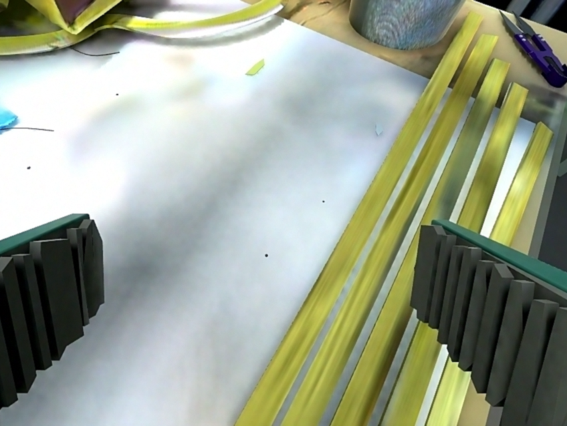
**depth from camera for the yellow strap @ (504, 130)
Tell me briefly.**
Approximately 9.3 inches.

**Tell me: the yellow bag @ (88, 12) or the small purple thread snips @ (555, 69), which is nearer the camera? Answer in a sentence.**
The closer one is the yellow bag.

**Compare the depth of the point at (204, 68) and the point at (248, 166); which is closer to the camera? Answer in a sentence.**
The point at (248, 166) is closest.

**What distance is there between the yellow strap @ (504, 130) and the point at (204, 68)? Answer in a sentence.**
I get 9.4 inches.

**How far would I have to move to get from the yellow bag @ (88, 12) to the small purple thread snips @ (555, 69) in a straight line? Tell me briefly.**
Looks like 14.7 inches.

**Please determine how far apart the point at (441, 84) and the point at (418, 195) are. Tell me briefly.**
approx 4.5 inches

